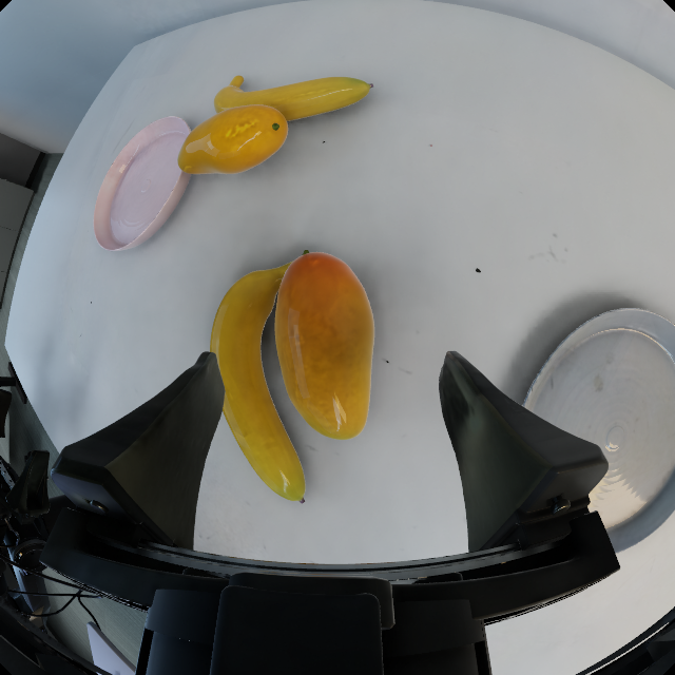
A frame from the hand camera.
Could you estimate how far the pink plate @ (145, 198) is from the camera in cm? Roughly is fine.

32 centimeters

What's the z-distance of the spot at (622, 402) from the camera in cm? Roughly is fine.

17 centimeters

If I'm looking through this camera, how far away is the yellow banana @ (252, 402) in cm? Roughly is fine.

22 centimeters

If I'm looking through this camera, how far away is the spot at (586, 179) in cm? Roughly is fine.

18 centimeters

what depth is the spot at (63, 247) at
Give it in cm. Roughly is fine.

39 centimeters

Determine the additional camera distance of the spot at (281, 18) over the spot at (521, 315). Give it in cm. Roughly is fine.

9 centimeters

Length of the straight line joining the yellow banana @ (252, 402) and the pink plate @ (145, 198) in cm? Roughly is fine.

29 centimeters

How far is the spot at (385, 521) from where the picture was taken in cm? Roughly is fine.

22 centimeters

